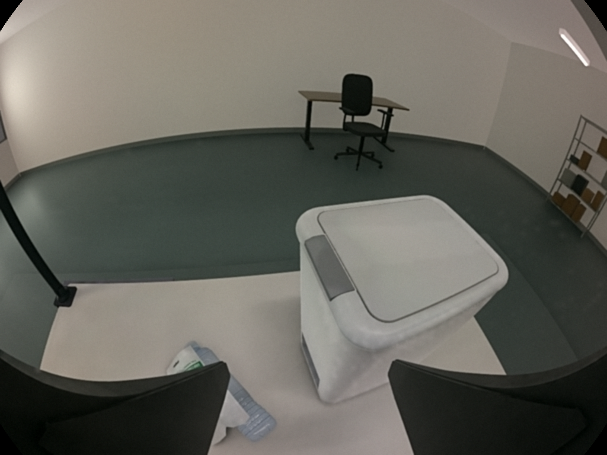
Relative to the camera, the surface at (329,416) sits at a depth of 381 millimeters.
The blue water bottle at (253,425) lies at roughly 318 millimeters from the camera.
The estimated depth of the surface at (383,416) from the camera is 378 millimeters.
